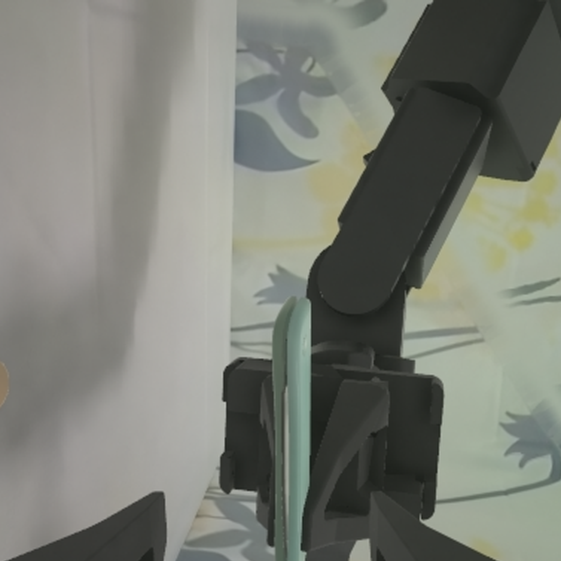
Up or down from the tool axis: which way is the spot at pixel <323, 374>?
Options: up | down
down
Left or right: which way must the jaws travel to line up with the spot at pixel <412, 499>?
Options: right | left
right
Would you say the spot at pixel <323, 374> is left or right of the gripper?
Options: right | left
right
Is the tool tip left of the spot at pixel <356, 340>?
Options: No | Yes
Yes
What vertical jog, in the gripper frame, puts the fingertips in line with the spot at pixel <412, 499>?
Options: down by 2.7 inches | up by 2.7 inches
down by 2.7 inches
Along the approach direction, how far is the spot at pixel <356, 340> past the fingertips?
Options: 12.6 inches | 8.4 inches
8.4 inches
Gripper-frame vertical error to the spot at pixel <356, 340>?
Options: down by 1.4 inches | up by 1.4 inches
down by 1.4 inches
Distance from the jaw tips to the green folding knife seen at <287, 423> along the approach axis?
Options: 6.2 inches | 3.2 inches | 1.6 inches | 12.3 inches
1.6 inches
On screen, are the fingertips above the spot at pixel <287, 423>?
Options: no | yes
no
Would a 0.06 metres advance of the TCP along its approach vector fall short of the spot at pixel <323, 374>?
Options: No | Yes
Yes
